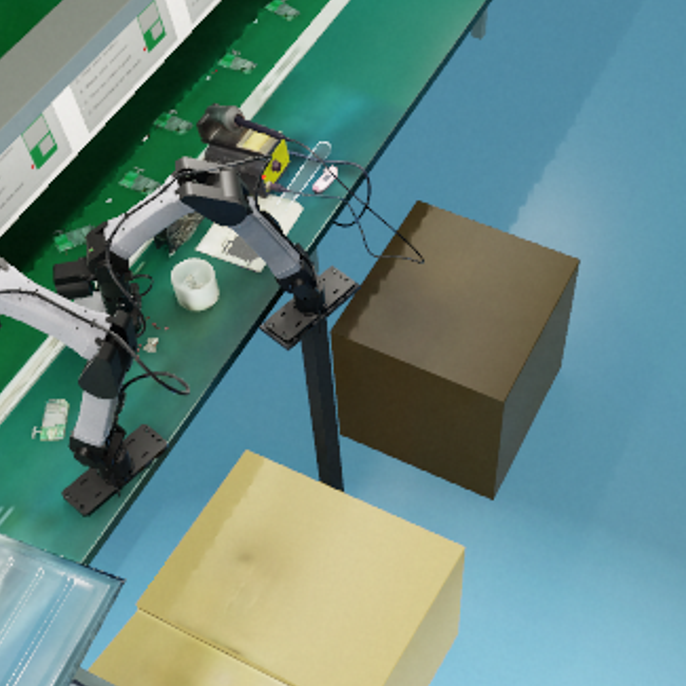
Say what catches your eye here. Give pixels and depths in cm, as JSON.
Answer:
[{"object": "yellow cardboard carton", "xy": [300, 541], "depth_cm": 247.0}]

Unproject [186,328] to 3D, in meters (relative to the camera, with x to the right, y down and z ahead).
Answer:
(-0.312, -0.030, 2.390)

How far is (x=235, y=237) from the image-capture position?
2.521m

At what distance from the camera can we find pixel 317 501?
2.522 m

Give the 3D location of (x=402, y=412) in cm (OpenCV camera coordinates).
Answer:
(14.6, 17.1, 290.4)

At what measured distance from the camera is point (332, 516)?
2.500 metres

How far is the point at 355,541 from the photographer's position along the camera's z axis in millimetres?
2463

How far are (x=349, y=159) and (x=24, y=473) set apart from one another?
985mm

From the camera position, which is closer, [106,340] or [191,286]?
[106,340]

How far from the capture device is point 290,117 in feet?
8.967

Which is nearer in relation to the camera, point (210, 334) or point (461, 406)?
point (210, 334)

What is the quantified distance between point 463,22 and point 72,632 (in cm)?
174.3

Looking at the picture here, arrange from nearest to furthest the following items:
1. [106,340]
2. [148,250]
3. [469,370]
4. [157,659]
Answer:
1. [106,340]
2. [157,659]
3. [148,250]
4. [469,370]

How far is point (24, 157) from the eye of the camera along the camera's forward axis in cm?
206.2

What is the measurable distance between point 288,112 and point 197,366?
72.6 centimetres

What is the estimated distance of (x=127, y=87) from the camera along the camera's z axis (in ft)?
7.375

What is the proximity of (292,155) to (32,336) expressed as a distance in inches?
27.40

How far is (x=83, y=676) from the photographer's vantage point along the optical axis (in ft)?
7.316
